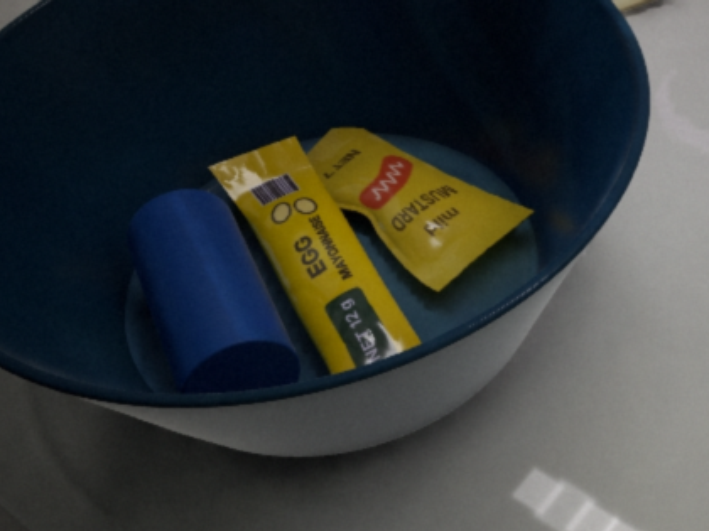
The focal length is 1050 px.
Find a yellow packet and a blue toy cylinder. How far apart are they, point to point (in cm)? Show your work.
Yellow packet: at (294, 196), depth ≈ 31.0 cm
Blue toy cylinder: at (193, 245), depth ≈ 26.9 cm
Offset across the image ≈ 2.4 cm
Depth offset = 31.0 − 26.9 = 4.1 cm
Straight-line distance = √(offset across the image² + depth offset²) = √(2.4² + 4.1²) = 4.8 cm
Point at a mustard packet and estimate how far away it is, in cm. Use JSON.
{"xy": [461, 226], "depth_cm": 29.9}
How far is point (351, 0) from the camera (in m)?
0.317
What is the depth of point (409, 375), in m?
0.207
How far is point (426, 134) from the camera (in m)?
0.329
